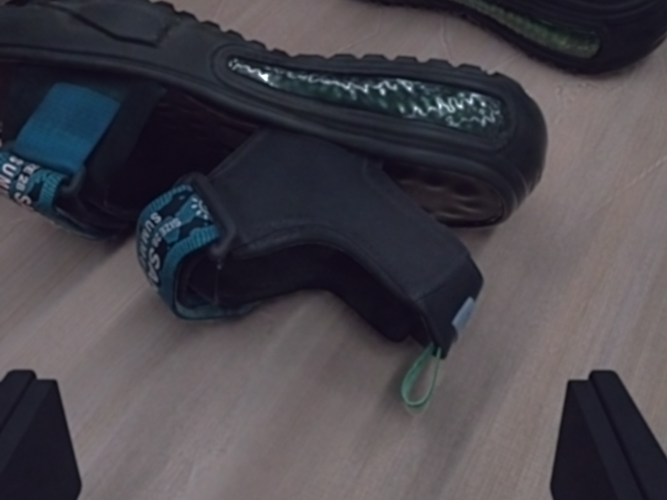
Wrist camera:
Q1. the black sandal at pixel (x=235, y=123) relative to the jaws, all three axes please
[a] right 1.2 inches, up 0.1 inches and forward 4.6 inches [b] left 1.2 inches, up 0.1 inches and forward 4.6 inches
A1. [b] left 1.2 inches, up 0.1 inches and forward 4.6 inches

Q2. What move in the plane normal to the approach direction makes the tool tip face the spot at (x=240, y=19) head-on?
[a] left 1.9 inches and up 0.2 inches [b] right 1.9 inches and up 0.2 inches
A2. [a] left 1.9 inches and up 0.2 inches

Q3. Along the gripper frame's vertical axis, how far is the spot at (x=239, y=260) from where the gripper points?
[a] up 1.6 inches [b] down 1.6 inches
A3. [b] down 1.6 inches

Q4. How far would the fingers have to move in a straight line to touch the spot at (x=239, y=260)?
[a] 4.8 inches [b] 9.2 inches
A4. [a] 4.8 inches

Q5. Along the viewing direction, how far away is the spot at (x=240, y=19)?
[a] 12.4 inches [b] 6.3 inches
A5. [a] 12.4 inches

